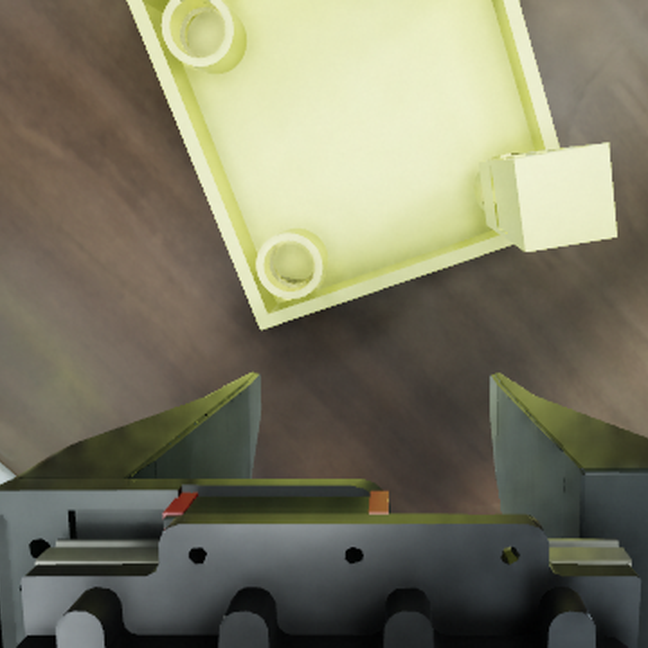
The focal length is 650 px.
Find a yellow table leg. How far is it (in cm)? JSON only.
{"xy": [513, 206], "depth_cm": 22.1}
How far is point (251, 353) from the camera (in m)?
0.36
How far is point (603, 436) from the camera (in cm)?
11.8
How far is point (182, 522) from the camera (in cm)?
8.4
